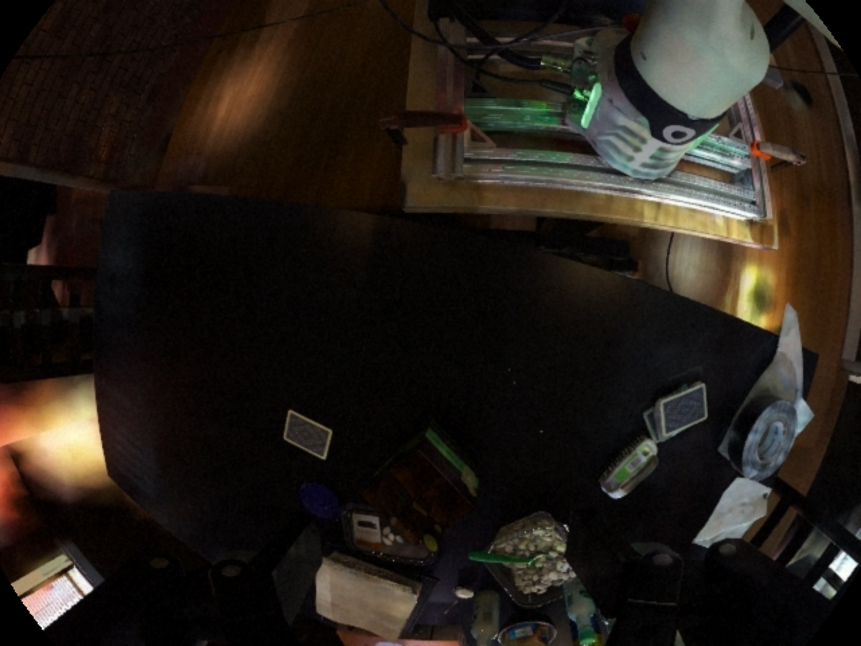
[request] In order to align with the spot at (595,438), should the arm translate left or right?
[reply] right
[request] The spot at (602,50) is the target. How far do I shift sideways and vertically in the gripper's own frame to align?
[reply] right: 186mm, then up: 389mm
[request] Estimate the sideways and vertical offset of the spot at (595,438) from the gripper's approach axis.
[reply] right: 247mm, then down: 72mm
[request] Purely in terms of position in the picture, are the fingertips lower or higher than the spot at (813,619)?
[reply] higher
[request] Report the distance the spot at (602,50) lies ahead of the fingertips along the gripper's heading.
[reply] 117mm
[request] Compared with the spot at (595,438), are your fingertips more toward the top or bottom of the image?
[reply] bottom
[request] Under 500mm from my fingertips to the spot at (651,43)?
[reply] yes
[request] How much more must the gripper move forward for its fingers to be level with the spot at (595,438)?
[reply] 356mm
